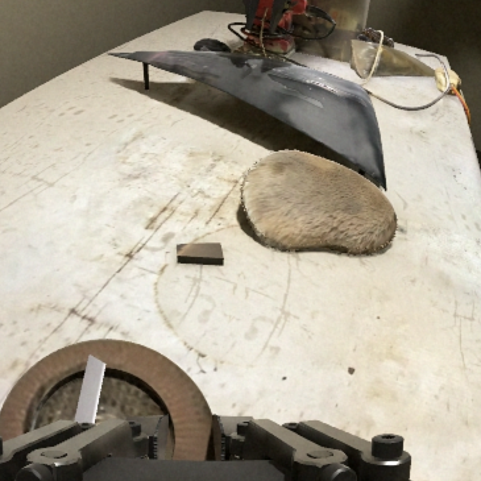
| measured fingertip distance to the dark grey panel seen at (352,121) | 40.6 cm |
